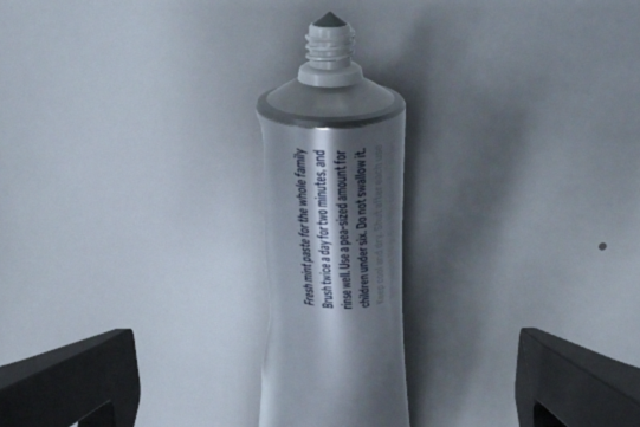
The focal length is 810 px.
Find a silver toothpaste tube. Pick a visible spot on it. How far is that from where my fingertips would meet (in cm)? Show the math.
Where the fingertips would meet: at (327, 360), depth ≈ 14.5 cm
Silver toothpaste tube: at (317, 134), depth ≈ 16.8 cm
Ahead = object depth − fingertip depth = 16.8 − 14.5 = 2.3 cm
Right of the fingertips ≈ -0.3 cm
Down from the fingertips ≈ -4.3 cm
Straight-line distance = √(ahead² + right² + down²) = √(2.3² + (-0.3)² + (-4.3)²) = 4.9 cm
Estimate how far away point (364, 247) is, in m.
0.182
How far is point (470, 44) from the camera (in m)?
0.198
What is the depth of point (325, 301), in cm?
18.8
